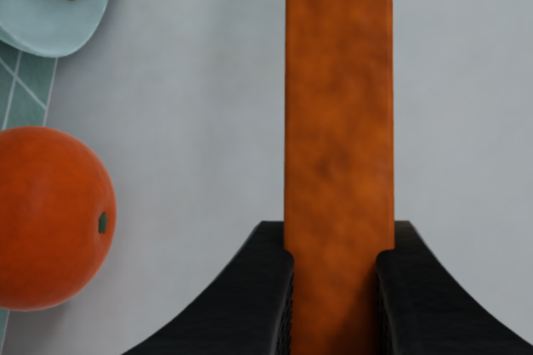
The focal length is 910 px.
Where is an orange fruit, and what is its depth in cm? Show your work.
Position in the image: (53, 233)
Edges: (26, 125), (26, 311)
Span in pixels = 311 - 125 = 186 px
Physical span: about 7.2 cm
Distance from the camera = focal length * physical span / span in pixels = 910 * 7.2 / 186 = 35.2 cm
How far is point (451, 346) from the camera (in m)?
0.09
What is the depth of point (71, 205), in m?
0.34
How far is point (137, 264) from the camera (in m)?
0.41
